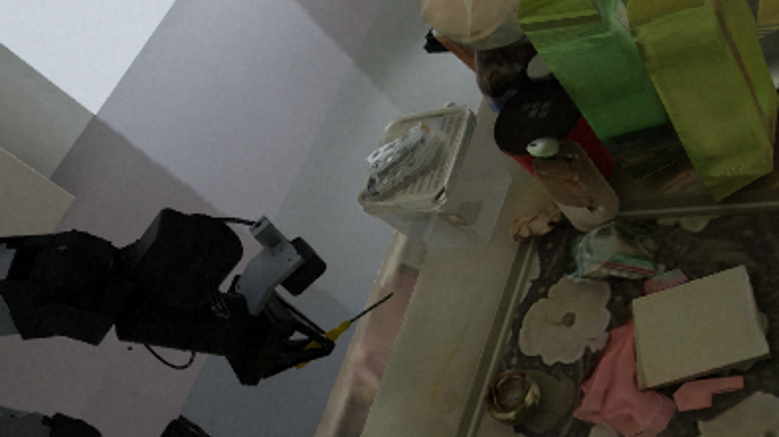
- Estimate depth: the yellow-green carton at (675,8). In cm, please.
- Approximately 53.9 cm
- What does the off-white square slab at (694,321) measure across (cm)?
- Approximately 9.7 cm
